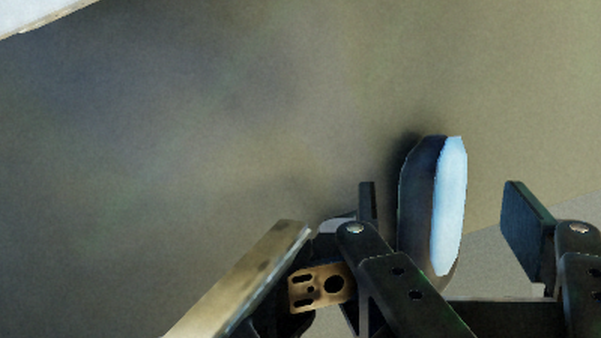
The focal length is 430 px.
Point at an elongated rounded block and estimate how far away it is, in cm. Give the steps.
Pixel: (424, 181)
Edges: (398, 212), (464, 214)
Apparent size = sqrt((464 - 398)^2 + (214 - 212)^2) = 66 px
Physical size: about 3.0 cm
Depth = focal length * physical size / apparent size = 430 * 3.0 / 66 = 19.5 cm
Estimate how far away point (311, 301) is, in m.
0.121
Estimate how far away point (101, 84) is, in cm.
16.1
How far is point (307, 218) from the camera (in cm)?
21.0
